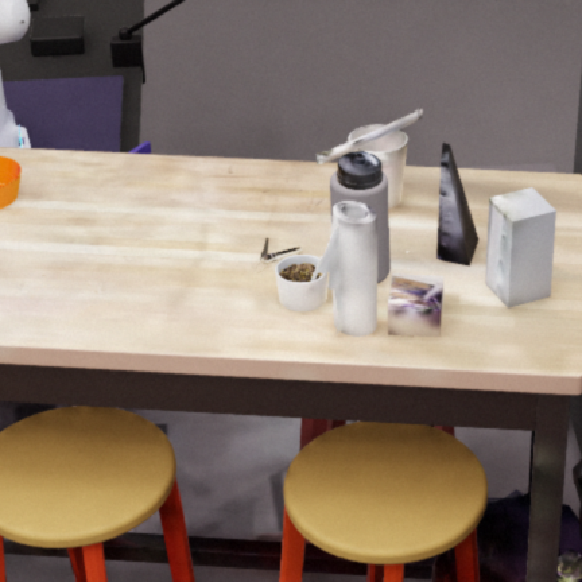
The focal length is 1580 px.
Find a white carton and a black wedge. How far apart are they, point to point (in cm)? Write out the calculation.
White carton: pixel (531, 240), depth ≈ 241.4 cm
Black wedge: pixel (462, 247), depth ≈ 255.0 cm
Gap in the image plane ≈ 10.4 cm
Depth gap = 255.0 − 241.4 = 13.6 cm
Total distance = √(gap in the image plane² + depth gap²) = √(10.4² + 13.6²) = 17.1 cm
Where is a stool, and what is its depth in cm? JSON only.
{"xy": [68, 451], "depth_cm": 264.2}
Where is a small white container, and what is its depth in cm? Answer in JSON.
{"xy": [317, 298], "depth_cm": 244.3}
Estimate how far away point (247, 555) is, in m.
2.967
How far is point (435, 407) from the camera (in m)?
2.381
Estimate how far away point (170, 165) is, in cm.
282.4
